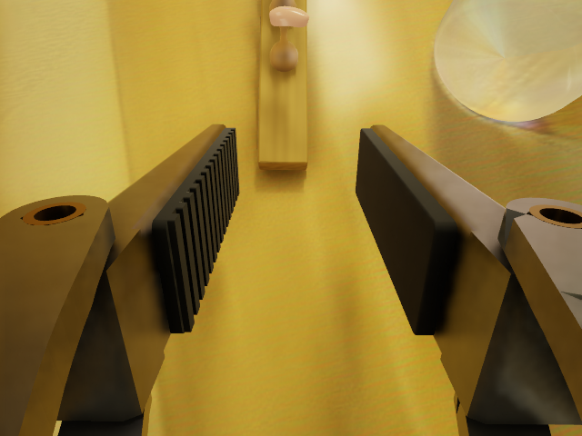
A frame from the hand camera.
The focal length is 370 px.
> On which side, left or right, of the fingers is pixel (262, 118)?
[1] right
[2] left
[2] left
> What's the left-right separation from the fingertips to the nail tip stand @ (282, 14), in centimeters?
Left 0.5 centimetres.
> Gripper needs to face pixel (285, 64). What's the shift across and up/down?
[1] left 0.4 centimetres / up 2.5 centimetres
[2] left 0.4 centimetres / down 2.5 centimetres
[1] left 0.4 centimetres / up 2.5 centimetres
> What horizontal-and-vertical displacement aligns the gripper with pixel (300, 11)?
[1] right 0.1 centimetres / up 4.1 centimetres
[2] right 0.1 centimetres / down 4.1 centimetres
[1] right 0.1 centimetres / up 4.1 centimetres
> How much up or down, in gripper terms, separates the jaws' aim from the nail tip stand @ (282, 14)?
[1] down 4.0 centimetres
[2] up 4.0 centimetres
[2] up 4.0 centimetres
